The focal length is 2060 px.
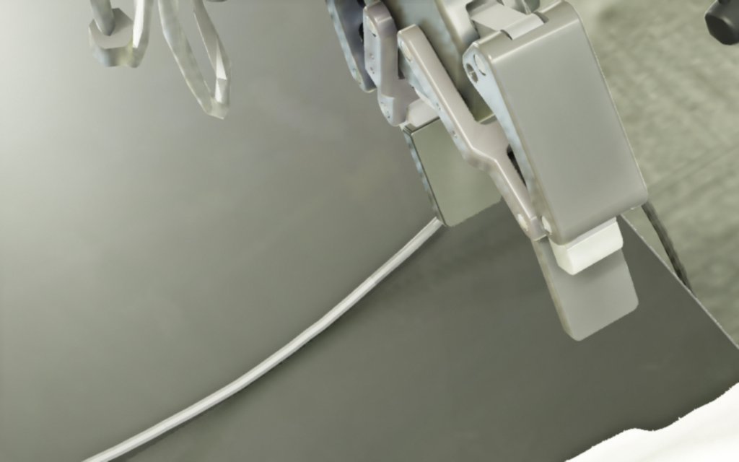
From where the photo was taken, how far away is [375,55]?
596 mm

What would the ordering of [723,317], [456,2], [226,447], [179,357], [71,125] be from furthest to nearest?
[723,317] > [71,125] > [179,357] > [226,447] > [456,2]

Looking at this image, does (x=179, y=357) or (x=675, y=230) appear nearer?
(x=179, y=357)

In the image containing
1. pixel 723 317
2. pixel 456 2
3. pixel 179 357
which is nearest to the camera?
pixel 456 2

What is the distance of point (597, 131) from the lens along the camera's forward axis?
522mm

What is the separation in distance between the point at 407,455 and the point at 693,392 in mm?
163

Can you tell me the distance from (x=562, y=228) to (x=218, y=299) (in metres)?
0.796

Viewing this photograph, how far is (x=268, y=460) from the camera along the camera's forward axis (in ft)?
3.851

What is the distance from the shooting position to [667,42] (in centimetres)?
257.5

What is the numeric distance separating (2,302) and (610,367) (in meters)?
0.488

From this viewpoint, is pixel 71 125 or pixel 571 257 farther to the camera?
pixel 71 125

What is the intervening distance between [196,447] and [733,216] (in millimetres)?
1196

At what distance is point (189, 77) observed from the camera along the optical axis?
527 millimetres

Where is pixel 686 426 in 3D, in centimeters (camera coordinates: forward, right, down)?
(102.6, 15.8, 9.8)

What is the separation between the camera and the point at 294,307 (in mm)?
1267

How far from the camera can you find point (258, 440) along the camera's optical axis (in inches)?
46.86

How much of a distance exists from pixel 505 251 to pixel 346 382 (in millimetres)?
123

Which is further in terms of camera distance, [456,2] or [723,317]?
[723,317]

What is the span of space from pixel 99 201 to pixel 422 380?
0.376 metres

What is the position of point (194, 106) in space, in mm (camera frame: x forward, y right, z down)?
(1489, -127, -90)

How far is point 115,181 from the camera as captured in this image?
1.461 m

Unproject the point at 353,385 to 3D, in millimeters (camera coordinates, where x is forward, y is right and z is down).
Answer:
(1190, -9, 89)

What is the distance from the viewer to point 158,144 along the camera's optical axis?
1.473m
